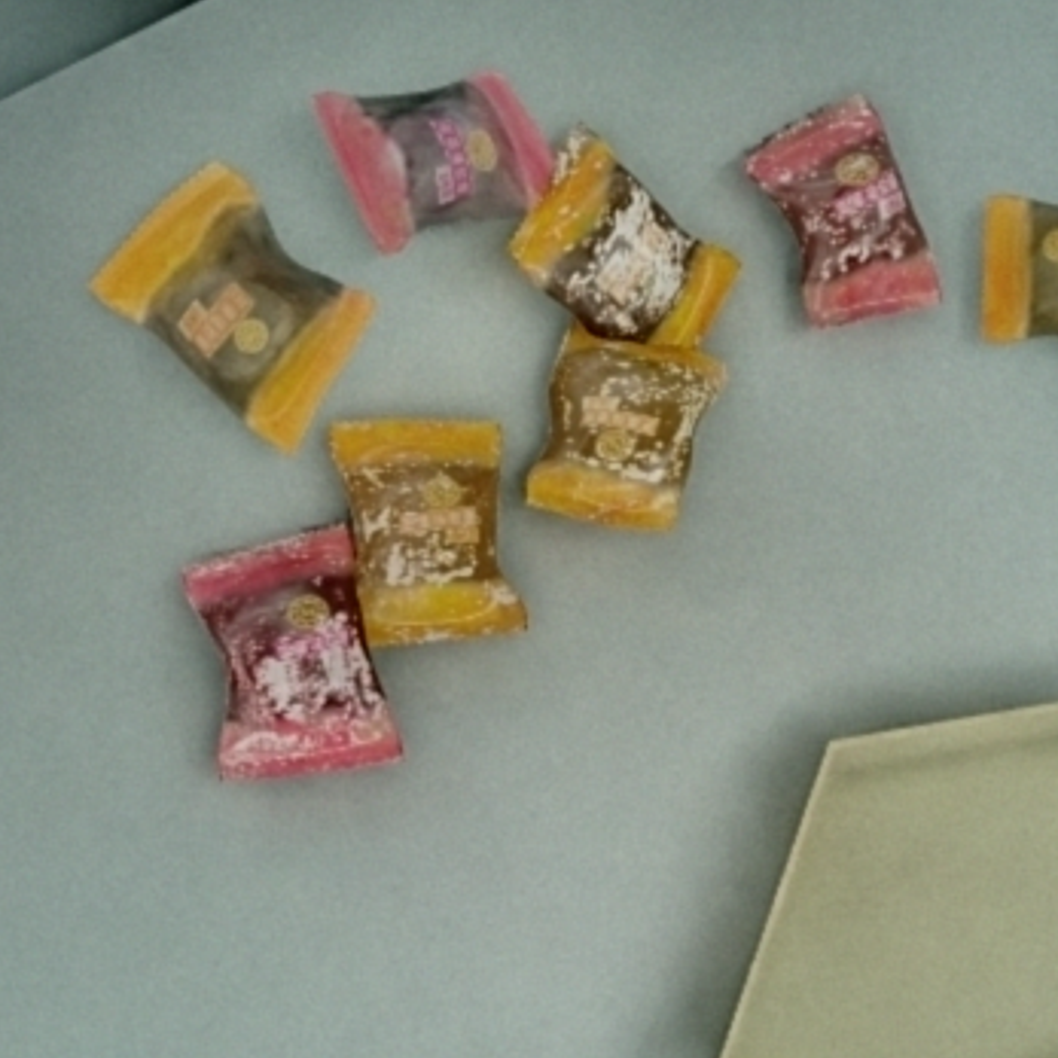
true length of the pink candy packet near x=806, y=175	7 centimeters
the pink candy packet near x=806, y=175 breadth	4 centimeters
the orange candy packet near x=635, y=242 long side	7 centimeters
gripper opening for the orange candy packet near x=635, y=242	4 centimeters
